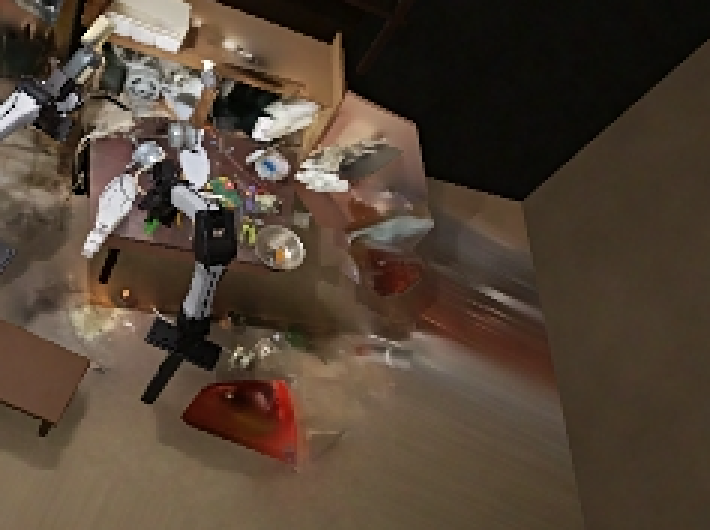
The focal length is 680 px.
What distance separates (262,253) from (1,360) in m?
0.830

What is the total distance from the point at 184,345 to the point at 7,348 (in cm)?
53.2

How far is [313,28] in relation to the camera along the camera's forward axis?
96.82 inches

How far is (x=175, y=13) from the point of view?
2.047 metres

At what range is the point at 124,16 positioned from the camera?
6.510 feet

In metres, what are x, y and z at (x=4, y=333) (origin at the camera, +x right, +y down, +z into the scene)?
(-1.013, 0.199, 1.889)

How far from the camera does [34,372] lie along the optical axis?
187.5 cm

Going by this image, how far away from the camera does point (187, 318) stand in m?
1.749

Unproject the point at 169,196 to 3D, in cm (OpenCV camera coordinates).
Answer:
(-48.6, -18.0, 174.5)

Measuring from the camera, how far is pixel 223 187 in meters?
2.201

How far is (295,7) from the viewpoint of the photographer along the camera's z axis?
7.812 ft

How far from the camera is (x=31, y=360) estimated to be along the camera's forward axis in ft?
6.194

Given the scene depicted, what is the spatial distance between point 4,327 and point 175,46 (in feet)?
3.270

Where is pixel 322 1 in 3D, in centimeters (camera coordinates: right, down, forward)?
(-11.7, -91.5, 236.9)

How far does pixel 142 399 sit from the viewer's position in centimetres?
216.2

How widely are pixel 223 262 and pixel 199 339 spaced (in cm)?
29.2

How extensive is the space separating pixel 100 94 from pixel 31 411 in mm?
1063
